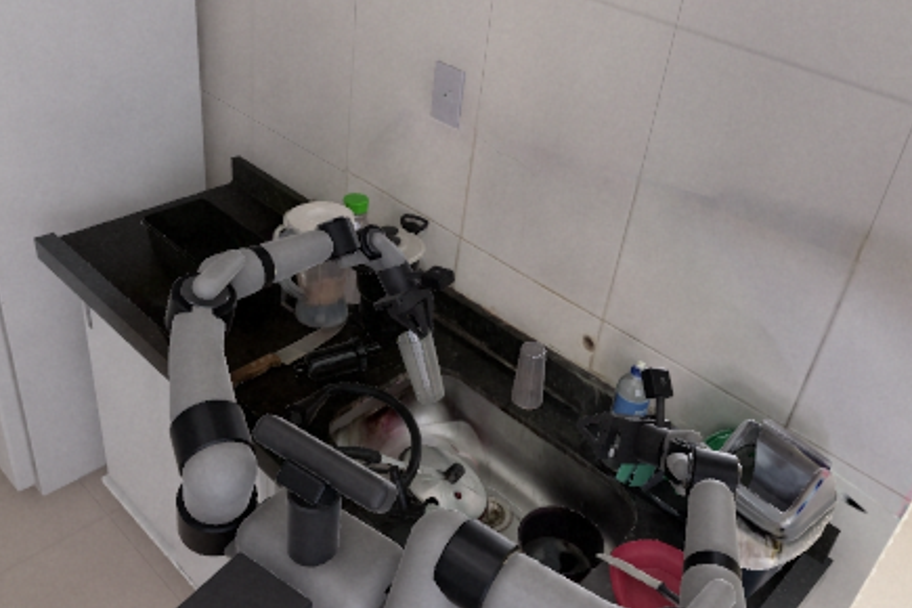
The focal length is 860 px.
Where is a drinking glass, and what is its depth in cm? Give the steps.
Location: (422, 357)
Edge pixels: (412, 331), (435, 402)
Size in the image = sqrt((435 - 412)^2 + (402 - 331)^2) = 75 px
True size ≈ 12.8 cm
Depth = focal length * true size / size in the image = 860 * 12.8 / 75 = 146.8 cm
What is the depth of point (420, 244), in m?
1.793
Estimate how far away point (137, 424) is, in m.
2.146
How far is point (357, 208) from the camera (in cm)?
182.1
